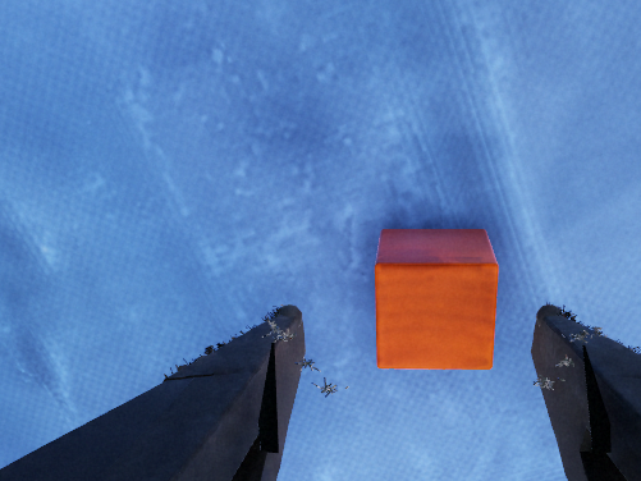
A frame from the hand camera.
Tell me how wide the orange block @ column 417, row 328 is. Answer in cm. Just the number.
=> 2.5
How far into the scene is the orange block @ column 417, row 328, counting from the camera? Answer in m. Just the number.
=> 0.132
